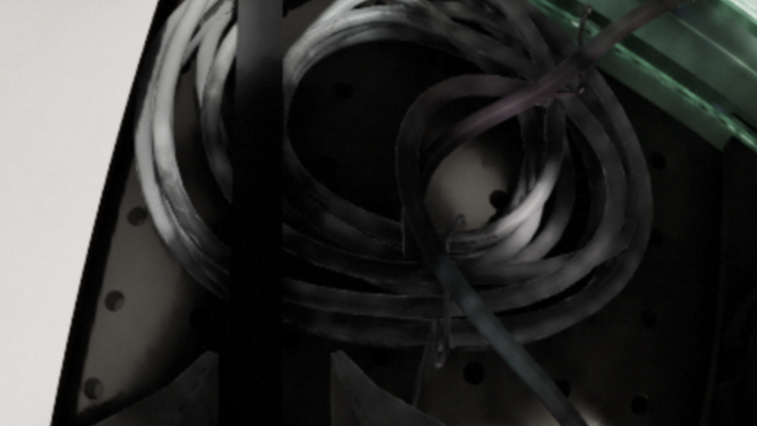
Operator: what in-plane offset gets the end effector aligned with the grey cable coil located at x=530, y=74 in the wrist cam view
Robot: Go 7.0 cm right and 7.7 cm up.
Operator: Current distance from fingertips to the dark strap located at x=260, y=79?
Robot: About 7.8 cm.
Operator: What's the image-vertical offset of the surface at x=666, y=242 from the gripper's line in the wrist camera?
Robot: A correction of 3.1 cm up.
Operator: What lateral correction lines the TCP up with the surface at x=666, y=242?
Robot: 11.7 cm right or so.
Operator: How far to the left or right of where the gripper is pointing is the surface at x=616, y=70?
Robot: About 10.8 cm right, I think.
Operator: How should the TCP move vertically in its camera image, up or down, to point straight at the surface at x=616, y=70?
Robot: Up, in its own frame.
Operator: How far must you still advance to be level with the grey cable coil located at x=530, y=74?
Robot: It's 2.7 cm.
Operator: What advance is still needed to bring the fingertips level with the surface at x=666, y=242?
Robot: Something like 2.8 cm.
